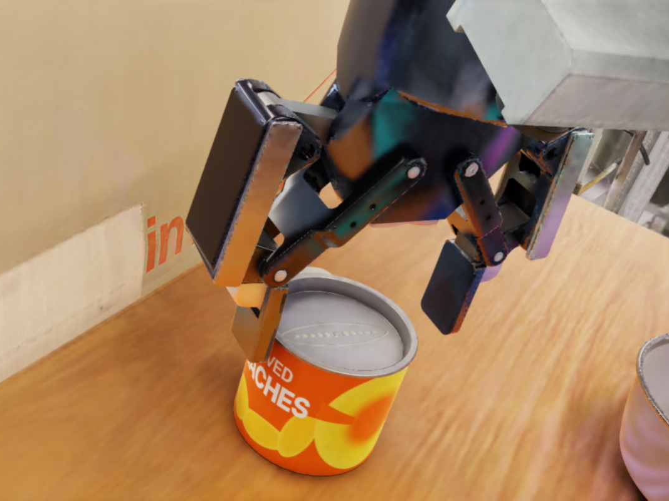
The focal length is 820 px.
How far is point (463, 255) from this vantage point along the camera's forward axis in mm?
340

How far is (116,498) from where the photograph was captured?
0.298 m

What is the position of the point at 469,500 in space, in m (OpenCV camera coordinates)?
(0.057, 0.106, 0.347)

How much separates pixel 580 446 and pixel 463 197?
0.558 ft

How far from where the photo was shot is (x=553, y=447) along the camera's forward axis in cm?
39.2

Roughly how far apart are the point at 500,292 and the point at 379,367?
7.84 inches

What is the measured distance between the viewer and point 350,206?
10.70 inches

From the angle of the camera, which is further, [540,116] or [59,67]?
[59,67]

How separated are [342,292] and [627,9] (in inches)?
8.10

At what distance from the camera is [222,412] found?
0.350m

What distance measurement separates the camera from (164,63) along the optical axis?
16.13 inches

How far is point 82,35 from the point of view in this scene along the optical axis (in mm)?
353

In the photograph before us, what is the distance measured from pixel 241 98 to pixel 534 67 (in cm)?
11.3

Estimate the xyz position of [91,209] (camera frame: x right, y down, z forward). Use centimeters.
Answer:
(-11.5, -1.9, 39.0)

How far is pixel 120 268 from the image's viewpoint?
42.0 centimetres

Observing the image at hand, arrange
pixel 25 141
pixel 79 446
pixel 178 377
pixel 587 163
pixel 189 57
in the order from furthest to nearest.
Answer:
1. pixel 587 163
2. pixel 189 57
3. pixel 178 377
4. pixel 25 141
5. pixel 79 446

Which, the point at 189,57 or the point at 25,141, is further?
the point at 189,57
